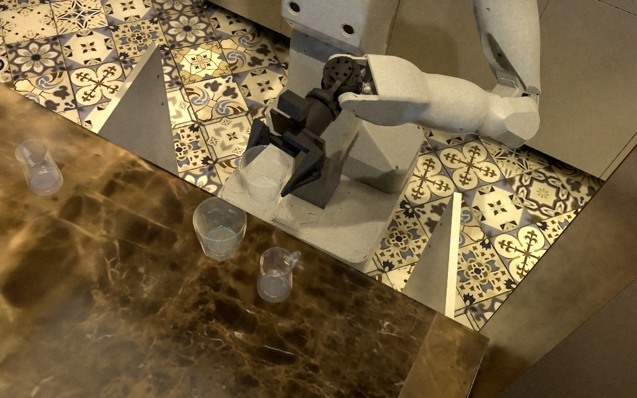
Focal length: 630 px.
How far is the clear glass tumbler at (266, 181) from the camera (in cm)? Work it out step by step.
Physical size ≈ 10.3 cm
Edges: (261, 145), (270, 208)
Size in pixels = √((270 - 261)² + (208 - 145)²) = 64 px
Depth = focal length · physical size / size in pixels = 630 · 10.3 / 64 = 101.4 cm
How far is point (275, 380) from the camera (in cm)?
89.2
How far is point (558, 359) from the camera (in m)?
0.60
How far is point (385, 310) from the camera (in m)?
0.97
